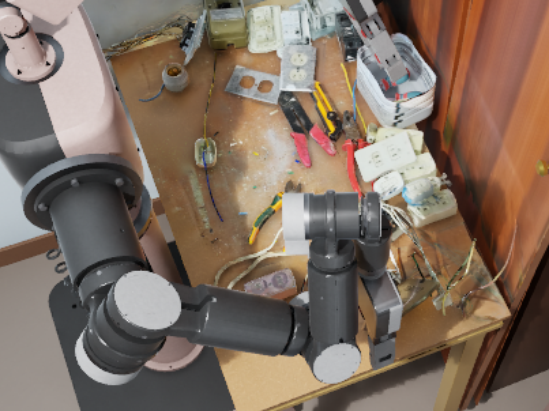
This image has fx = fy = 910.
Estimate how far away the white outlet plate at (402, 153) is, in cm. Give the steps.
True size: about 11.3 cm
Opposite edges: (359, 167), (412, 145)
Size in pixels = sqrt((412 - 359)^2 + (167 - 145)^2) = 57 px
Depth = focal length * true size / size in pixels = 910 * 11.3 / 57 = 180.4 cm
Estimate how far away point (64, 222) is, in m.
1.232
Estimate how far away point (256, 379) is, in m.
1.647
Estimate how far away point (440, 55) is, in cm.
180.1
